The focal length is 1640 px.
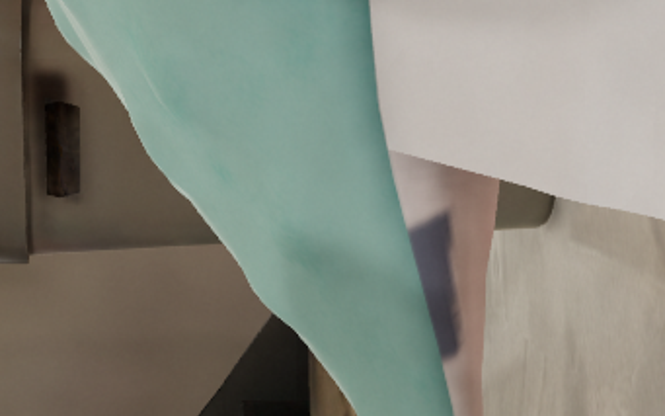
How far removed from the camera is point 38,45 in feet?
4.78

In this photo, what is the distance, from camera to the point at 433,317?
15.1 cm

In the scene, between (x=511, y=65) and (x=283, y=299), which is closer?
(x=511, y=65)

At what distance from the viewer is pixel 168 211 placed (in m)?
1.57

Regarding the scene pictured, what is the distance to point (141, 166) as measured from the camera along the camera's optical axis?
153.6 cm

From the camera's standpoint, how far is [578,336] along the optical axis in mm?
1555

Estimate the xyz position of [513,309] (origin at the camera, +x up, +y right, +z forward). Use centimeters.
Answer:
(-11.1, 19.9, 180.5)

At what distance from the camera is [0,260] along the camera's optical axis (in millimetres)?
1582

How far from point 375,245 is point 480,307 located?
1.5 centimetres

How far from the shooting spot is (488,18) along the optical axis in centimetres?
13.0

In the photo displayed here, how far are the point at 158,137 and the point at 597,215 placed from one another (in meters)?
1.35

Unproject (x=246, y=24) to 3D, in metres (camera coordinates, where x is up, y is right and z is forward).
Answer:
(0.016, -0.007, 0.142)

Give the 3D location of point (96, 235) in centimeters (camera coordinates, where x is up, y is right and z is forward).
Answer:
(-2.6, -22.4, 157.4)

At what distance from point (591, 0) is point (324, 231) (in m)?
0.04

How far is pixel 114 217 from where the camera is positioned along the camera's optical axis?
156.4cm

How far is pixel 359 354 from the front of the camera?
15.8 centimetres
